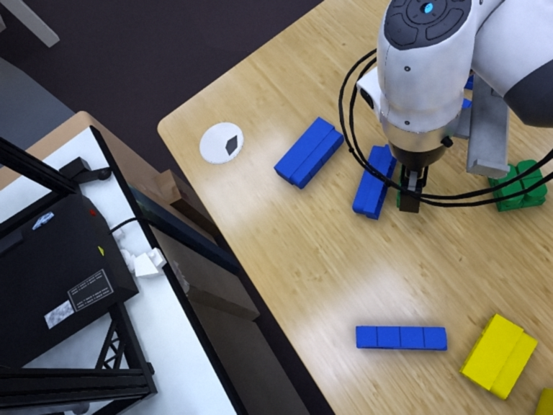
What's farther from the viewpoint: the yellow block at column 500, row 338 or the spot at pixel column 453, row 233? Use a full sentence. Between the yellow block at column 500, row 338 and the spot at pixel column 453, row 233, the more distant from the lens is the spot at pixel column 453, row 233.
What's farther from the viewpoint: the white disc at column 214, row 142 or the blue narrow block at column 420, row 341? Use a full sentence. Between the white disc at column 214, row 142 and the blue narrow block at column 420, row 341, the more distant from the lens is the white disc.
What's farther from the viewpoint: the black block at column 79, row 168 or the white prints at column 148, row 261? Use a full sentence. Between the black block at column 79, row 168 and the white prints at column 148, row 261, the more distant from the lens is the black block.
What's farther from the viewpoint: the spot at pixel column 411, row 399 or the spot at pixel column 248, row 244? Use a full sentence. Between the spot at pixel column 411, row 399 and the spot at pixel column 248, row 244, the more distant from the lens is the spot at pixel column 248, row 244.
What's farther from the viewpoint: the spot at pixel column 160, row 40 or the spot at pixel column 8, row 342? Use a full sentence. Between the spot at pixel column 160, row 40 and the spot at pixel column 8, row 342, the more distant from the lens is the spot at pixel column 160, row 40.
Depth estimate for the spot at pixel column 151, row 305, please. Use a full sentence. The spot at pixel column 151, row 305 appears at a camera distance of 70.6 centimeters.
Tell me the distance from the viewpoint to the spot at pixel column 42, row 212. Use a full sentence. The camera is separated from the spot at pixel column 42, row 212 by 78.5 centimeters.
